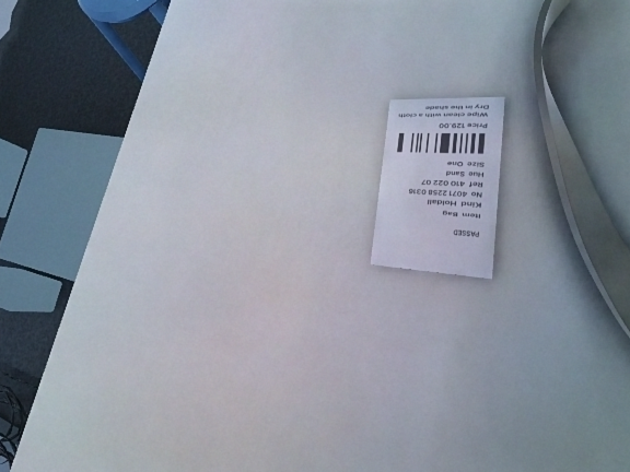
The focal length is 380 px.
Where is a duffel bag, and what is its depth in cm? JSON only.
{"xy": [606, 255], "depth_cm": 15.4}
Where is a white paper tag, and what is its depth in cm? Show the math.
Location: (415, 215)
Edges: (431, 271), (443, 98)
Apparent size = √((443 − 431)² + (271 − 98)²) = 173 px
Real size ≈ 9.0 cm
Distance = focal length × real size / apparent size = 380 × 9.0 / 173 = 19.8 cm
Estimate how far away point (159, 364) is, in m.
0.22
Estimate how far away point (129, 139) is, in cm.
26.4
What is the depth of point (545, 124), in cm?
16.7
